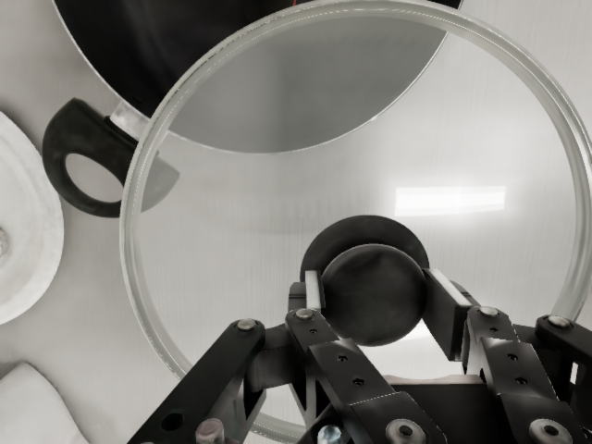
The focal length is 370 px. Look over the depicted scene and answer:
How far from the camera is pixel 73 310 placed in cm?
37.1

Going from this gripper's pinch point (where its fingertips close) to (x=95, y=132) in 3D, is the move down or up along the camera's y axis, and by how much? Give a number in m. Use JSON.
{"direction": "up", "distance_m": 0.083}

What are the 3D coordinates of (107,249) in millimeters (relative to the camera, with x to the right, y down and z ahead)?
(-179, 26, 356)

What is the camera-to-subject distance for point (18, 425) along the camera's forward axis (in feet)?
1.102

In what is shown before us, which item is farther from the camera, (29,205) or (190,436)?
(29,205)

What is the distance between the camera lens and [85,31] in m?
0.234

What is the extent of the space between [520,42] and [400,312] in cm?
28.8

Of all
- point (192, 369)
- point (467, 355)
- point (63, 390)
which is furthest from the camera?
point (63, 390)

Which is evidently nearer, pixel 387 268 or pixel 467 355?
pixel 467 355

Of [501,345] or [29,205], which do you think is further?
[29,205]

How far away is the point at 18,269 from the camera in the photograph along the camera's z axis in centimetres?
35.4

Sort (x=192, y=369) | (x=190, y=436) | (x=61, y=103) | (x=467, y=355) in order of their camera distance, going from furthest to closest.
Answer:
(x=61, y=103) > (x=467, y=355) > (x=192, y=369) > (x=190, y=436)

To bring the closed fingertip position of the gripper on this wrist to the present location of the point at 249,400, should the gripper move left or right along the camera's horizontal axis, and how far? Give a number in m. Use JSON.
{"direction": "left", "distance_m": 0.046}

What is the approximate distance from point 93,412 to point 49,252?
18.8 cm

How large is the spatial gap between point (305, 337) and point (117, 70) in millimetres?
232

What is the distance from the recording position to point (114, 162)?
22.8 centimetres

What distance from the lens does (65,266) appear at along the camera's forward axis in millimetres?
360

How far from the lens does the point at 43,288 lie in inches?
13.56

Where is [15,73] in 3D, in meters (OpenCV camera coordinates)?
(-0.238, -0.126, 0.318)

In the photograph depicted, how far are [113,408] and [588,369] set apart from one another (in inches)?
17.13

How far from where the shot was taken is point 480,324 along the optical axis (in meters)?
0.114

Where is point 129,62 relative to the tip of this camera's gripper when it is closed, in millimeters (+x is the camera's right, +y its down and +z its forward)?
(-157, -149, 114)

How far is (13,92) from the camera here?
32.2 centimetres

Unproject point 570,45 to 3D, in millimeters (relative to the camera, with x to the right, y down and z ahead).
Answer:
(230, -148, 314)

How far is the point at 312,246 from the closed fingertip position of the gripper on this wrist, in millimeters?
31

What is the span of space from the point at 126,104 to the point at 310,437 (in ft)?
0.704
